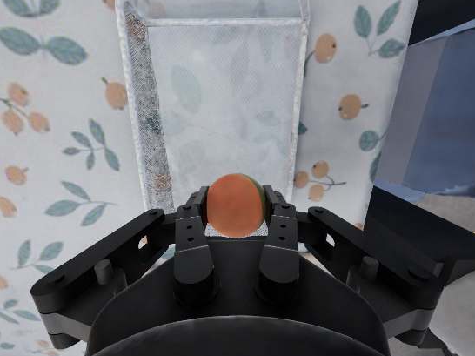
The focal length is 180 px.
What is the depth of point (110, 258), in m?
0.075
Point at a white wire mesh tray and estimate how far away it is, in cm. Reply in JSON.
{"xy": [232, 98], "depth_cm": 18.8}
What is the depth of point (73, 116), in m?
0.193
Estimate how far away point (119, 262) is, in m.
0.079
